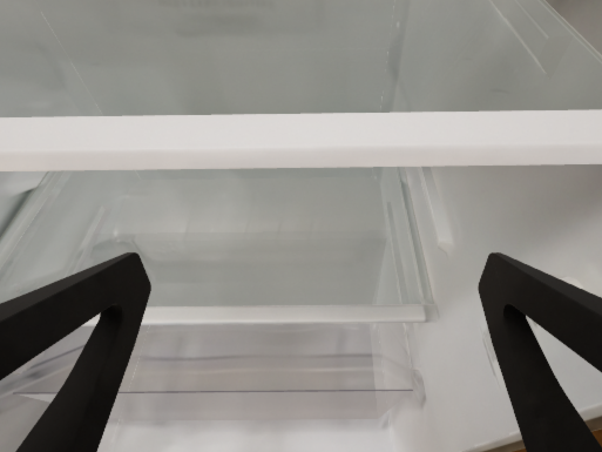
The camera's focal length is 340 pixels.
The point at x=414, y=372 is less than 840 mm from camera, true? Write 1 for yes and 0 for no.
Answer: 1
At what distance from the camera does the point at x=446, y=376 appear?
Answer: About 283 mm.
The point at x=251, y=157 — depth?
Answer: About 91 mm.
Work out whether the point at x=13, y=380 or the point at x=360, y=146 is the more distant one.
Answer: The point at x=13, y=380.
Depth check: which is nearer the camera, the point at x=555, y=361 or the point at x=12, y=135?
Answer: The point at x=12, y=135.
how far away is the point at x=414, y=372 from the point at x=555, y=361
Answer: About 268 mm.
